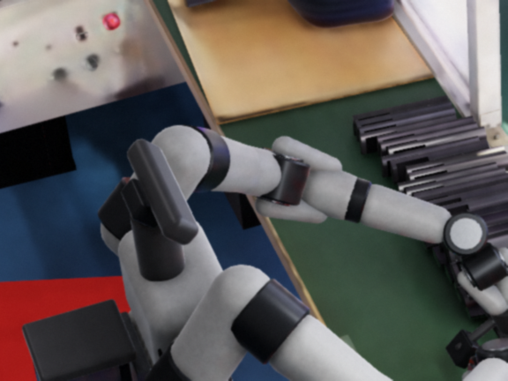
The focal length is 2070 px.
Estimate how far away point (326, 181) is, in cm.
297.4
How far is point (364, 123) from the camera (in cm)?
352.1
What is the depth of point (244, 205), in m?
4.605
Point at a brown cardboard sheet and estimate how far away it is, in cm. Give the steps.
Position in the image: (295, 62)
Edge pixels: (192, 62), (393, 18)
Size in the image = sqrt((393 - 192)^2 + (62 - 18)^2) = 206 px
True size: about 37.8 cm
Distance = focal length * true size / size in the image = 2070 * 37.8 / 206 = 379.8 cm
